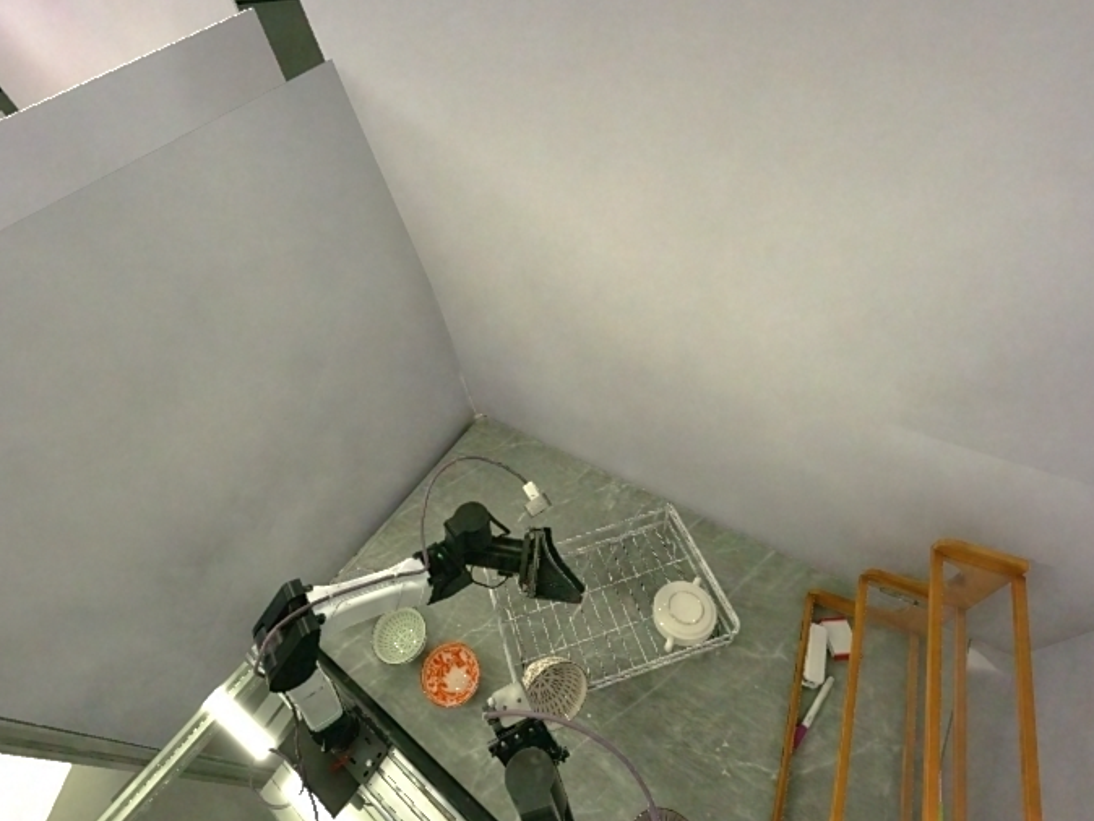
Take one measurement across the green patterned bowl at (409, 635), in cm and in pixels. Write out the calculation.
Real size ≈ 11.2 cm
Edge pixels: (371, 636), (426, 636)
Apparent size = 426 − 371 = 55 px
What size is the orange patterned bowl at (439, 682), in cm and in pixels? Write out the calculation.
Real size ≈ 11.6 cm
Edge pixels: (420, 674), (480, 674)
Apparent size = 480 − 420 = 60 px
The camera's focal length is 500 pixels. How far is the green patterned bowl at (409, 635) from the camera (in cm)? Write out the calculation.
Depth = focal length × real size / apparent size = 500 × 11.2 / 55 = 101.8 cm
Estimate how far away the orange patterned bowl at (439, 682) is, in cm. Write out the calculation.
Depth = focal length × real size / apparent size = 500 × 11.6 / 60 = 96.7 cm
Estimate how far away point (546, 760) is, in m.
0.552
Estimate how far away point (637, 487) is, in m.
1.191
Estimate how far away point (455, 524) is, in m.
0.770
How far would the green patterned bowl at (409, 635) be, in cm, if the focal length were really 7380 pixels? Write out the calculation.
Depth = focal length × real size / apparent size = 7380 × 11.2 / 55 = 1502.8 cm
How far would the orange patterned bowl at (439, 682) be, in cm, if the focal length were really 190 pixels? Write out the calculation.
Depth = focal length × real size / apparent size = 190 × 11.6 / 60 = 36.7 cm
